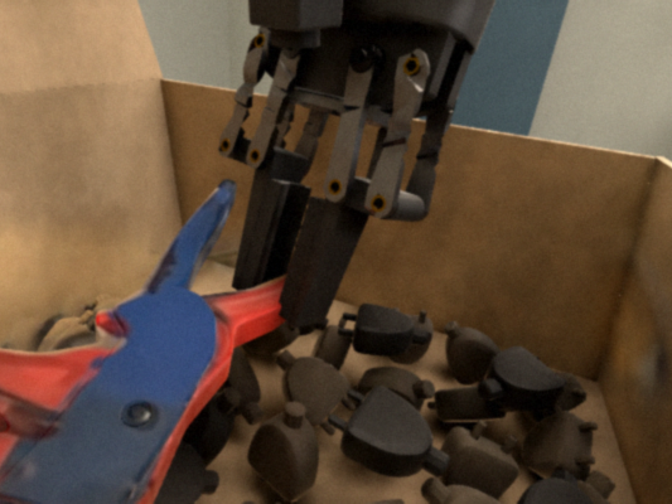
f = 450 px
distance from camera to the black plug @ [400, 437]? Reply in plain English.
Its depth is about 165 mm.
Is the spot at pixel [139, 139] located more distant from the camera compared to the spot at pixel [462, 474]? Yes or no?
yes
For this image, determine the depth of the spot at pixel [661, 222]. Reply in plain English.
Somewhere near 218 mm.
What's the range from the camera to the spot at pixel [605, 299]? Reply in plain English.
I'd say 263 mm.
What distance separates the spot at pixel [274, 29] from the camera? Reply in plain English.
Its depth is about 149 mm.
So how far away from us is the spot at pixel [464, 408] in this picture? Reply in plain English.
The camera is 223 mm from the spot at pixel [464, 408].
